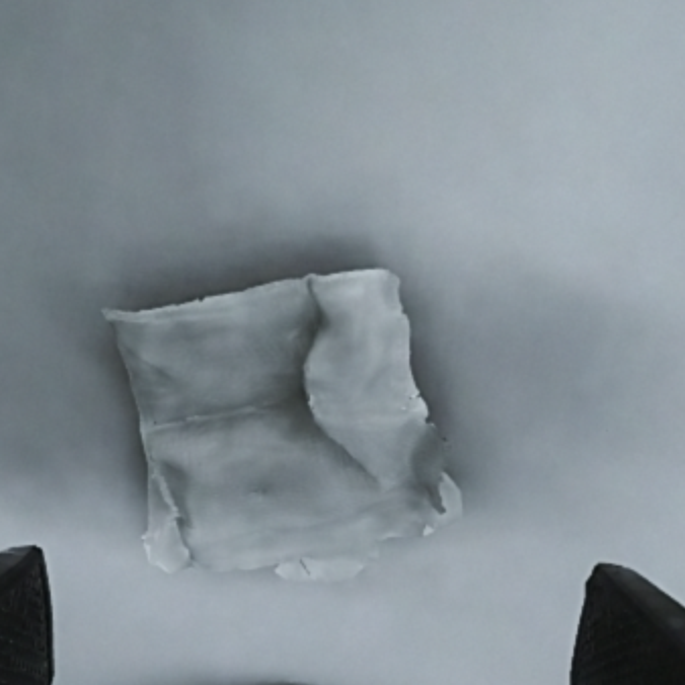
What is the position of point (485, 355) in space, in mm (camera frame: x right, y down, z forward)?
(25, 3, 148)

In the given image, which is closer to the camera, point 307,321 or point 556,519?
point 307,321

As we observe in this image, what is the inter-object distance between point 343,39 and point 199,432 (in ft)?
0.227

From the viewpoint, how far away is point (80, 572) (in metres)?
0.177

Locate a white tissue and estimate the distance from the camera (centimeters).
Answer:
(252, 428), 14.6 centimeters

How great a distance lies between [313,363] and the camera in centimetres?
12.8

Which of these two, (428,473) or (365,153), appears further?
(428,473)

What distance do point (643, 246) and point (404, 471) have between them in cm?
5.5

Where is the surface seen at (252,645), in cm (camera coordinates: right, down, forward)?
(-2.1, 7.1, 18.9)

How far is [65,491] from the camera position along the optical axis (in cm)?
16.5

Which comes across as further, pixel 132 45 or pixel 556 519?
pixel 556 519

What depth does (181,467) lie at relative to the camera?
0.150 m

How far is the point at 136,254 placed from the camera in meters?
0.138

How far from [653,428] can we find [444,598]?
59 mm

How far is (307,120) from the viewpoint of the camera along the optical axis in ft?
0.415

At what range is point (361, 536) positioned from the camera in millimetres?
164

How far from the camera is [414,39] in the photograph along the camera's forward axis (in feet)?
0.396

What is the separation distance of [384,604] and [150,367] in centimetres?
8.0
